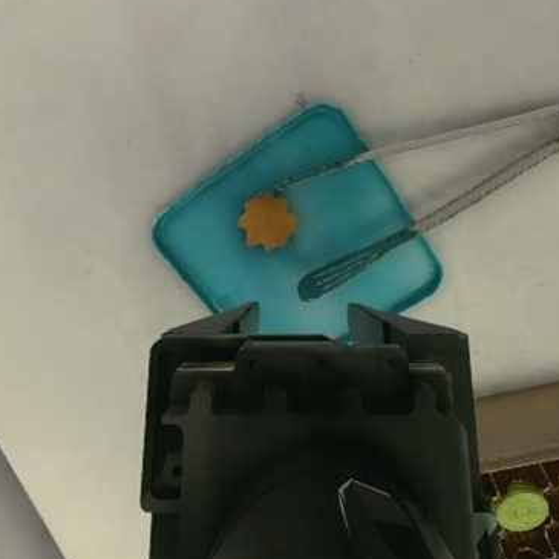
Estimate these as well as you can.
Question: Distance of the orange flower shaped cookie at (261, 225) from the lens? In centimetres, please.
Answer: It's 22.9 centimetres away.

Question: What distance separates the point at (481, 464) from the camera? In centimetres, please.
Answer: 27.9 centimetres or so.

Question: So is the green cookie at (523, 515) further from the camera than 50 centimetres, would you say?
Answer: nope

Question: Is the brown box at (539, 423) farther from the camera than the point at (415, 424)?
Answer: yep

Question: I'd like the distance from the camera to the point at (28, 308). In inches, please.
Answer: The point at (28, 308) sits about 11.6 inches away.

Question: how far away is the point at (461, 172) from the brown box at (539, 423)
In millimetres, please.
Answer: Around 225 millimetres.

